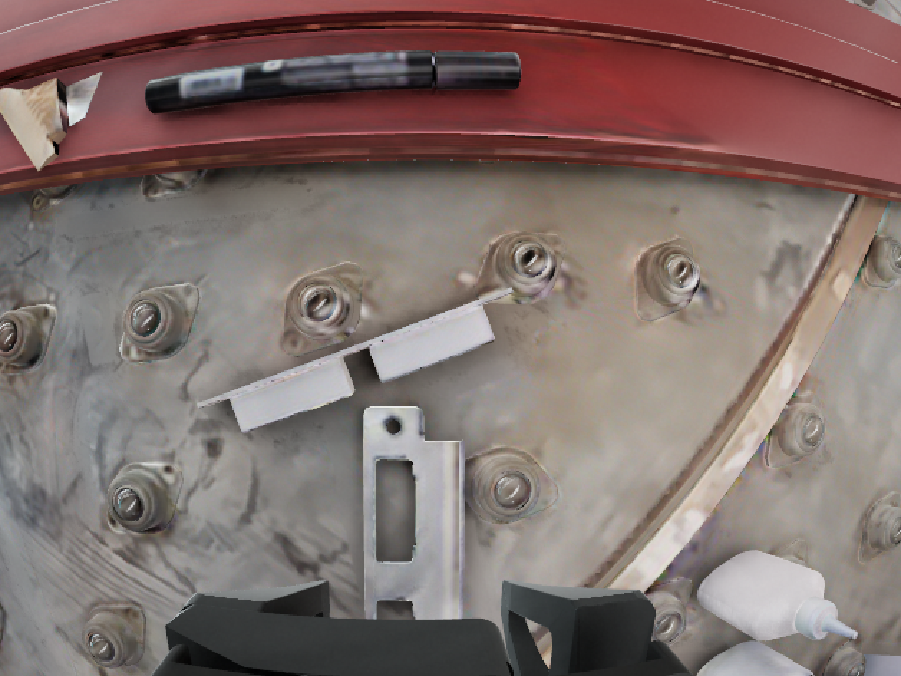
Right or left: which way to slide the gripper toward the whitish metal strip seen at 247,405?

left

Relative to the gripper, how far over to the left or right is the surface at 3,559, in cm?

20.7 cm left

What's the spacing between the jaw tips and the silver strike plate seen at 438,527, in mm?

33 mm

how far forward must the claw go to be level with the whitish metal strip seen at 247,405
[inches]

0.8 in

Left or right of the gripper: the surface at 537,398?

right

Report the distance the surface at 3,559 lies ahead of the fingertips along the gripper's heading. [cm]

2.4 cm

